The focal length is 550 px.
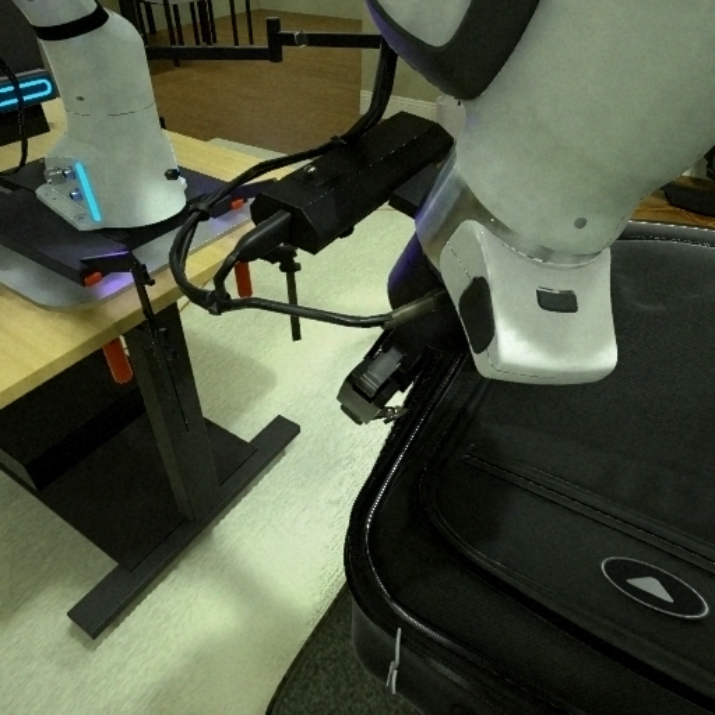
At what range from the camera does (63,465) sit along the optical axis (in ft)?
4.092

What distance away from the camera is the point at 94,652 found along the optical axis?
1.062 meters

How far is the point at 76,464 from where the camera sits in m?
1.277

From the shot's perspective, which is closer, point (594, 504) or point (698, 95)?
point (698, 95)

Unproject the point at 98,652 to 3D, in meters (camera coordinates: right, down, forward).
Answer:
(-0.498, 0.567, 1.062)

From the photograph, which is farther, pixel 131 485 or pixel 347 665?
pixel 131 485

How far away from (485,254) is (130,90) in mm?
612

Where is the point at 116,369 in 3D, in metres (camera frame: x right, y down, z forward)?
(-0.344, 0.017, 0.790)

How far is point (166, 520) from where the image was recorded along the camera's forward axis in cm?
117.6

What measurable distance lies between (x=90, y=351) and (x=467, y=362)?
44.7 centimetres

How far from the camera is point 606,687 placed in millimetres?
283

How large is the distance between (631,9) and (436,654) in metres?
0.343

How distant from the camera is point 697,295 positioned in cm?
42.8

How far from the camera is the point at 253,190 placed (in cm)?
82.0

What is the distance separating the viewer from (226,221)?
83.9 centimetres

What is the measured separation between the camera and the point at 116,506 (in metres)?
1.199

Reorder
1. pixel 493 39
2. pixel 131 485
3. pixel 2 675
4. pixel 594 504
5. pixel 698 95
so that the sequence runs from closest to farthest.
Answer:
1. pixel 698 95
2. pixel 493 39
3. pixel 594 504
4. pixel 2 675
5. pixel 131 485

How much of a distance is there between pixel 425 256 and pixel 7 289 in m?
0.636

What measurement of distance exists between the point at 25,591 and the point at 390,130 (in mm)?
1262

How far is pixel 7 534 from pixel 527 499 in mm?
1322

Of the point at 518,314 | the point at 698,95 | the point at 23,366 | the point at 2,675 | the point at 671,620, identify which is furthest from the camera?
the point at 2,675

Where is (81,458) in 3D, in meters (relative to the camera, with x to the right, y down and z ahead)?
(-0.641, 0.235, 1.285)

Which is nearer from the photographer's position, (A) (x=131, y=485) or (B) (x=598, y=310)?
(B) (x=598, y=310)
